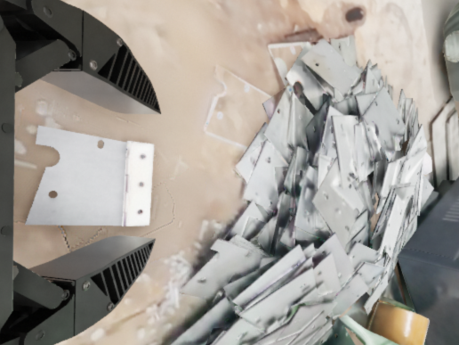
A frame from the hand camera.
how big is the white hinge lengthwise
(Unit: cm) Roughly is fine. 6 cm.
